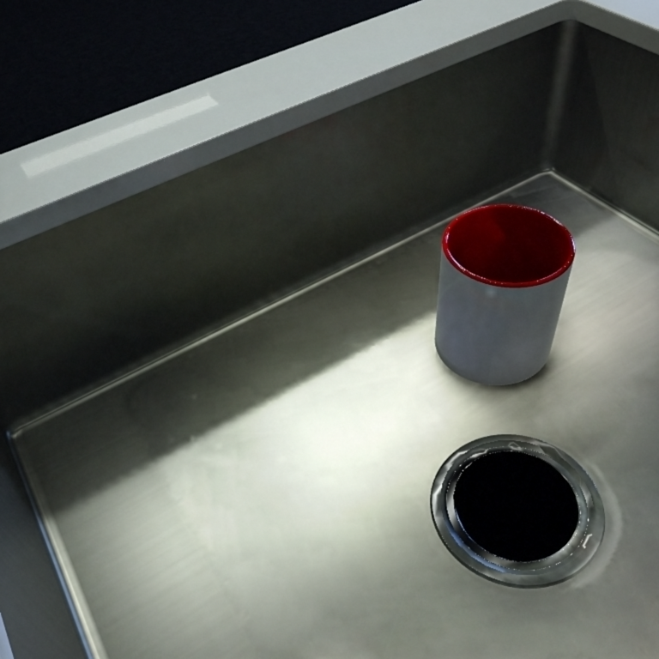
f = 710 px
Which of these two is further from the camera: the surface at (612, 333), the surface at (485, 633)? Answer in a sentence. I think the surface at (612, 333).
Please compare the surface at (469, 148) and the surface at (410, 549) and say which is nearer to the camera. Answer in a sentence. I'd say the surface at (410, 549).
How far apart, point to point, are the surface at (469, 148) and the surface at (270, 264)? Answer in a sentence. The distance is about 21.9 centimetres.
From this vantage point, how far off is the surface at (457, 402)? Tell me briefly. 54.2 centimetres.
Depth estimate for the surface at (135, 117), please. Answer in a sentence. It's 53.8 centimetres away.
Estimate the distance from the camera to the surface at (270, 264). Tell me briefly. Around 61.4 centimetres.
